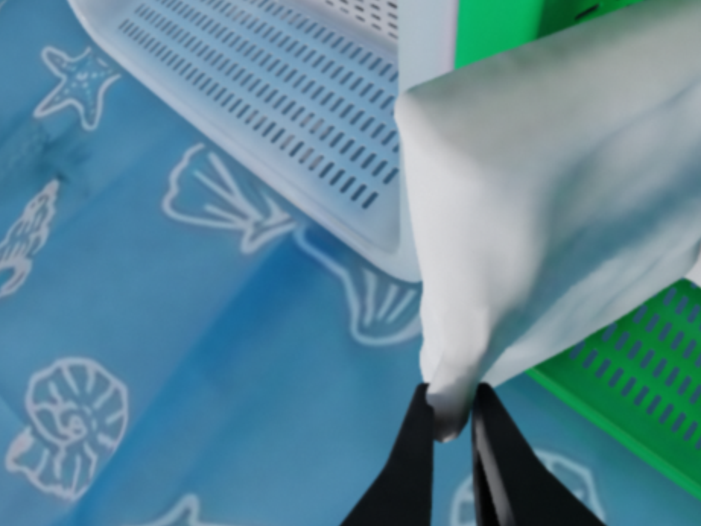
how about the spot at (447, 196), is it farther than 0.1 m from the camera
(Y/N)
N

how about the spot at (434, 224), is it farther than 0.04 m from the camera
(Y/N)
Y

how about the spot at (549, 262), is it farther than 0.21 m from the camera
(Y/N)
N

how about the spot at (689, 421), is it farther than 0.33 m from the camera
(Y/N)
N

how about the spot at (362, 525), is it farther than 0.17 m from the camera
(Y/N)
N

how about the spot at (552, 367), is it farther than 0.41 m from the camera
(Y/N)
N

